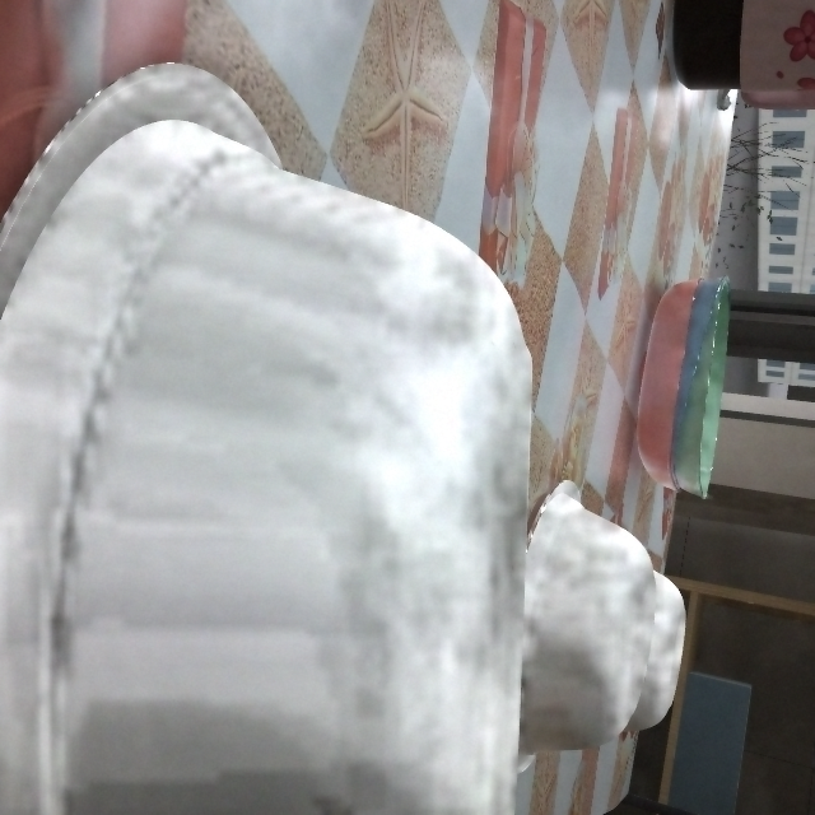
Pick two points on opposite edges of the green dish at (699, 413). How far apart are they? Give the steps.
Physical size ≈ 13.8 cm
Edges: (689, 492), (718, 290)
Size in pixels = √((718 − 689)² + (492 − 290)²) = 204 px
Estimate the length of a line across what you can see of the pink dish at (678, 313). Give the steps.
Physical size ≈ 13.4 cm
Edges: (656, 481), (677, 284)
Size in pixels = √((677 − 656)² + (481 − 284)²) = 198 px
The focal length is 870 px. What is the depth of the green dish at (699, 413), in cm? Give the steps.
Depth = focal length × physical size ÷ size in pixels = 870 × 13.8 ÷ 204 = 58.9 cm
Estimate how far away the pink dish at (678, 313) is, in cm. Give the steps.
Depth = focal length × physical size ÷ size in pixels = 870 × 13.4 ÷ 198 = 58.9 cm
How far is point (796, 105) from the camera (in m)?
0.570
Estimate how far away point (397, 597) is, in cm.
7.9
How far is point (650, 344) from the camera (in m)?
0.578
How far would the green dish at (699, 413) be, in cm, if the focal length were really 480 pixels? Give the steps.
Depth = focal length × physical size ÷ size in pixels = 480 × 13.8 ÷ 204 = 32.5 cm
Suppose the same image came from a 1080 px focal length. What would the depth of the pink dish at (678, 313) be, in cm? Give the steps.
Depth = focal length × physical size ÷ size in pixels = 1080 × 13.4 ÷ 198 = 73.1 cm
